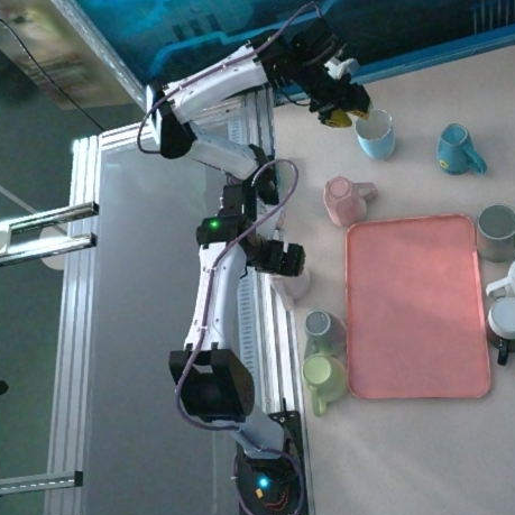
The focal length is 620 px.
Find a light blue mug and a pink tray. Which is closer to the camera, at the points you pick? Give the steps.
Light blue mug: pixel (371, 130), depth ≈ 142.7 cm
Pink tray: pixel (407, 311), depth ≈ 125.3 cm
Compare the depths: 125.3 < 142.7
Closer to the camera: pink tray
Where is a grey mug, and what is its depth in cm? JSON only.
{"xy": [495, 245], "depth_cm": 116.6}
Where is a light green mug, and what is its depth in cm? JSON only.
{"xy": [325, 384], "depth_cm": 114.7}
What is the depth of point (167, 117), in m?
1.093
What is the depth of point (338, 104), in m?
1.199
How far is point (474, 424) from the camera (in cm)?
112.8
